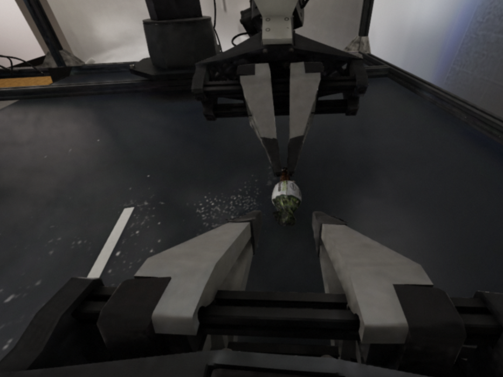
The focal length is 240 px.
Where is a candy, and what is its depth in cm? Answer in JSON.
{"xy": [283, 216], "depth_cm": 16.4}
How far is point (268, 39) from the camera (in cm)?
19.9
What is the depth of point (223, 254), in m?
0.087
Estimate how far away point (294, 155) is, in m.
0.195
